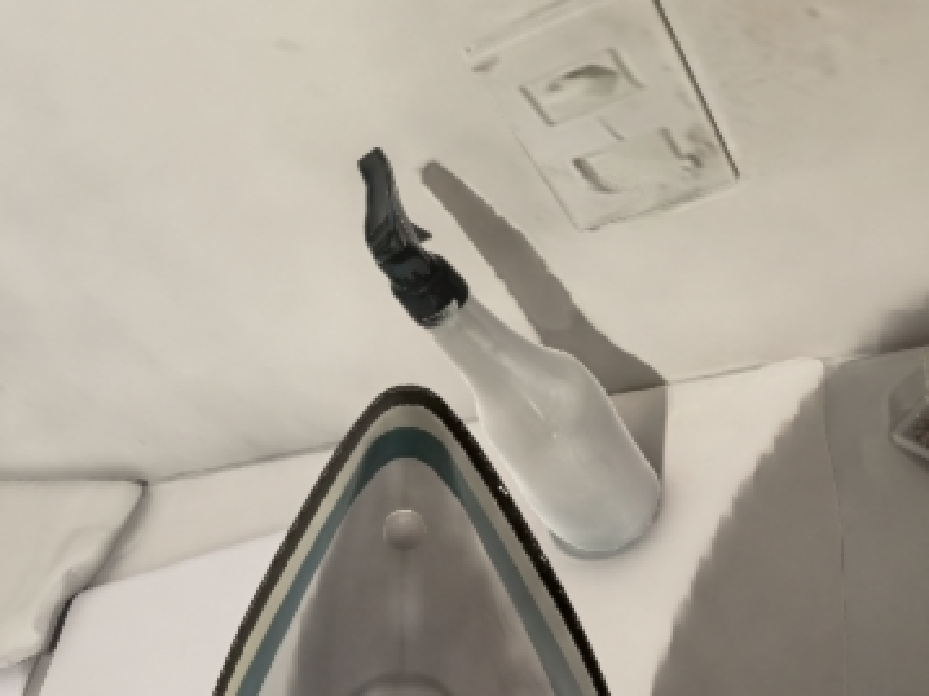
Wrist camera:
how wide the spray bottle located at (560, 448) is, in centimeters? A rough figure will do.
Around 6 cm.
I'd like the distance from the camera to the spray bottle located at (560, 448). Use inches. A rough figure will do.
Around 19 in.
